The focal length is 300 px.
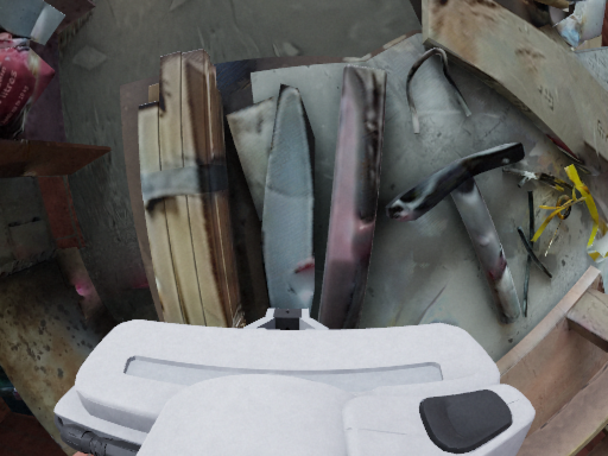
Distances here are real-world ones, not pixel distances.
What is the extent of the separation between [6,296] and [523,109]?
141.7 centimetres

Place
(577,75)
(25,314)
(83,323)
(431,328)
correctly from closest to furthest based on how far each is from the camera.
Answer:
(431,328), (577,75), (25,314), (83,323)

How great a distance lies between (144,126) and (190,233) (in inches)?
3.00

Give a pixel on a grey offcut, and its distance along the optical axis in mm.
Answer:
(257, 145), 196 mm

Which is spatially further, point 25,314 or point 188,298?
point 25,314

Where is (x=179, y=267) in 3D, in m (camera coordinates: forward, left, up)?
(0.177, 0.080, -0.026)

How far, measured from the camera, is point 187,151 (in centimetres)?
16.5

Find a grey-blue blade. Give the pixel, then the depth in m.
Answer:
(289,146), 0.192 m

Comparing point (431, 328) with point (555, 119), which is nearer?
point (431, 328)

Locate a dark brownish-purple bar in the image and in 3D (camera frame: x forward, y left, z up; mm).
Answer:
(340, 315), at (203, -26, -62)

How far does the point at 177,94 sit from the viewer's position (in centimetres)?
15.9

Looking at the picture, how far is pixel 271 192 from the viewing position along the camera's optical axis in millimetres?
198

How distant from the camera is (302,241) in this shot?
204mm

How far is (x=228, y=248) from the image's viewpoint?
20.2 cm

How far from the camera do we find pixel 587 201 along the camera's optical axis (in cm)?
19.8

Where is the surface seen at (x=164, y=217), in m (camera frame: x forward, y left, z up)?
(0.172, 0.088, 0.006)

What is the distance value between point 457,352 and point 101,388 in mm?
158

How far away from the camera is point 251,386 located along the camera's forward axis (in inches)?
2.75

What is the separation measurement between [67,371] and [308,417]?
1.329 meters

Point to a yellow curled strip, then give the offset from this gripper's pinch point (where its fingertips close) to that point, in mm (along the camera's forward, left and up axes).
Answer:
[586, 192], offset (-11, -288, 98)

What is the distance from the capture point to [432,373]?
4.36 inches
